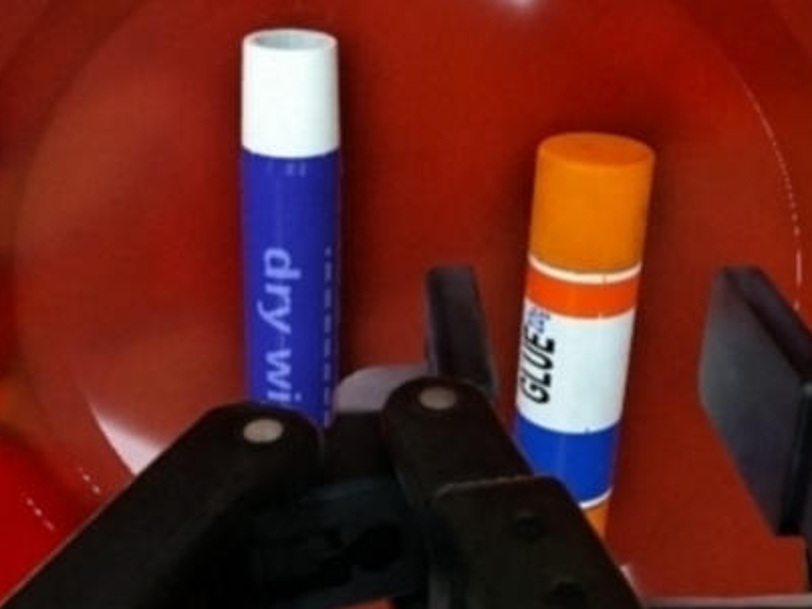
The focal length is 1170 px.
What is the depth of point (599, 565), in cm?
9.1
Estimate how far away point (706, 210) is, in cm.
21.4
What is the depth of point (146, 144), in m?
0.208
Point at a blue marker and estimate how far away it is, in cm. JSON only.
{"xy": [309, 188], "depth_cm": 19.3}
